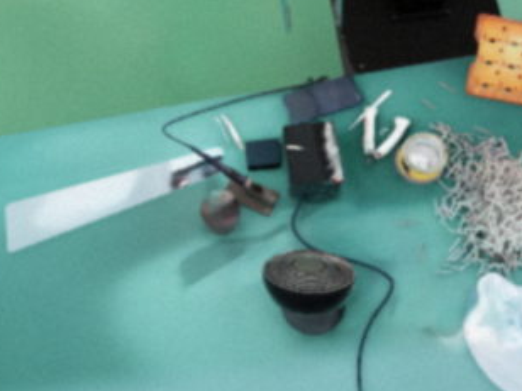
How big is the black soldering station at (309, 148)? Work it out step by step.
True span ≈ 15.6 cm
Opposite edges: (306, 123), (316, 194)
Span in the image = √((316 − 306)² + (194 − 123)²) = 72 px
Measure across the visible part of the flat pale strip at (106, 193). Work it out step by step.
True span ≈ 8.9 cm
Opposite edges: (101, 178), (114, 212)
Span in the image = √((114 − 101)² + (212 − 178)²) = 36 px
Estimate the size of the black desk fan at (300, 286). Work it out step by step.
True span ≈ 17.6 cm
Opposite edges: (262, 273), (345, 303)
Span in the image = √((345 − 262)² + (303 − 273)²) = 88 px
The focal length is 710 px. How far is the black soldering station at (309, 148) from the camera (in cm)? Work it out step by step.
Depth = focal length × true span / span in the image = 710 × 15.6 / 72 = 153.8 cm
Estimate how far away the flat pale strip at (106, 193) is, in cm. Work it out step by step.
Depth = focal length × true span / span in the image = 710 × 8.9 / 36 = 175.5 cm
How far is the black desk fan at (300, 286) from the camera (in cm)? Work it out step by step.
Depth = focal length × true span / span in the image = 710 × 17.6 / 88 = 142.0 cm
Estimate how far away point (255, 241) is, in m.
1.566
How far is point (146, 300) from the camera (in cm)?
154.8
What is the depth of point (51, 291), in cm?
158.0
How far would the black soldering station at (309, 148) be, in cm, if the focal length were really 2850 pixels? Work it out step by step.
Depth = focal length × true span / span in the image = 2850 × 15.6 / 72 = 617.5 cm
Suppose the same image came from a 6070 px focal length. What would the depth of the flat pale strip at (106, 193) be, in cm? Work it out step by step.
Depth = focal length × true span / span in the image = 6070 × 8.9 / 36 = 1500.6 cm
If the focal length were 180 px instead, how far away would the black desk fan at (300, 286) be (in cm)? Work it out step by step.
Depth = focal length × true span / span in the image = 180 × 17.6 / 88 = 36.0 cm
